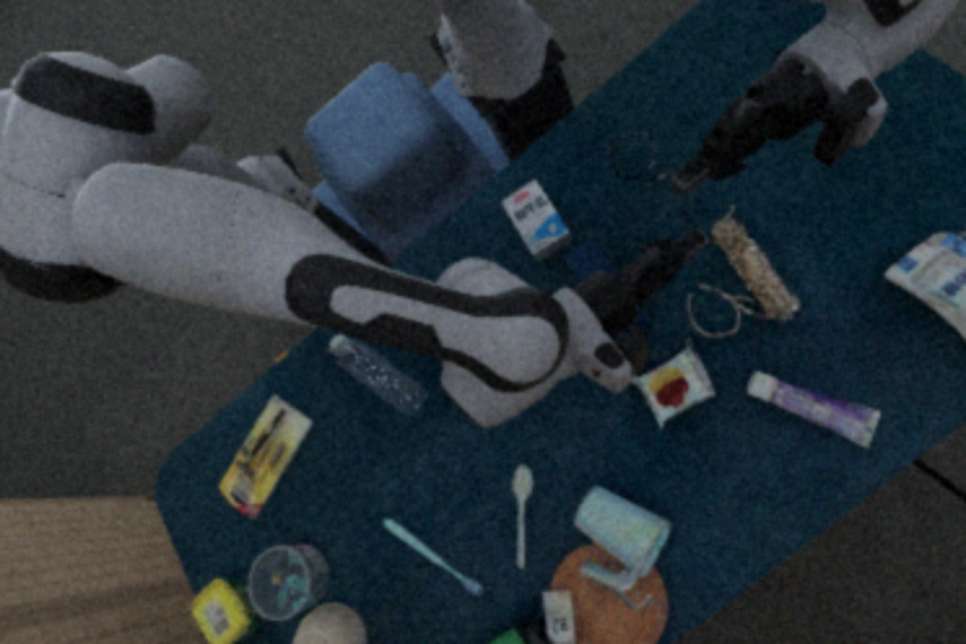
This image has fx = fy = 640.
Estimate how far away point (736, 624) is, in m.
1.455
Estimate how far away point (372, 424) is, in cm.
101.9
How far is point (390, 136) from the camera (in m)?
1.126
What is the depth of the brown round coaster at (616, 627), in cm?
80.7
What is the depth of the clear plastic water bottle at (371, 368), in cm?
102.4
